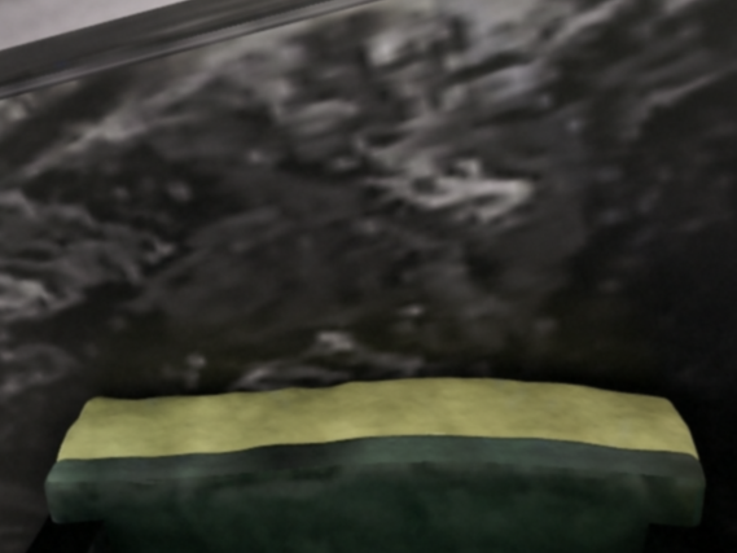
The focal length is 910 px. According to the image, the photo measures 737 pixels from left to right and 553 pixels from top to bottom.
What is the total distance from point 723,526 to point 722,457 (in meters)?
0.012

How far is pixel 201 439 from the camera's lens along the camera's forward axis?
0.110m

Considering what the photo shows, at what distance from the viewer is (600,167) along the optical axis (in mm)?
109

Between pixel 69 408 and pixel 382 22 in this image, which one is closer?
pixel 382 22

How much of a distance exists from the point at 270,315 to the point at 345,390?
0.53 inches

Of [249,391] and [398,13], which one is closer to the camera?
[398,13]

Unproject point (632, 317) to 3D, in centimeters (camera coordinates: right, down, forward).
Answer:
(3.4, 0.5, 11.7)

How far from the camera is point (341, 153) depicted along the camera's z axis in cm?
10.8

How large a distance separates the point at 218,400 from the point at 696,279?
63 mm

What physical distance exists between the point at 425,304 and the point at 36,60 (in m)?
0.058

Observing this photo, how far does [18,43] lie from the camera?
0.769 feet

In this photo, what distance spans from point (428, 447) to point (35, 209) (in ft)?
0.180

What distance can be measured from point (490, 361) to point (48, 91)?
64mm

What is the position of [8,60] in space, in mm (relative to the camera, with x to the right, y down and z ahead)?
(-49, -29, 123)

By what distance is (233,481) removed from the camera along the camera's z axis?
0.104 m

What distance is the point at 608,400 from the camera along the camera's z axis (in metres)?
0.115

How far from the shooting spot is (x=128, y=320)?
0.116 m

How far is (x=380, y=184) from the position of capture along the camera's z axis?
10.9 centimetres

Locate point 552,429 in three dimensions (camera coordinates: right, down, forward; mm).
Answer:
(22, 18, 108)

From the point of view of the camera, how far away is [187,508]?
0.106 meters
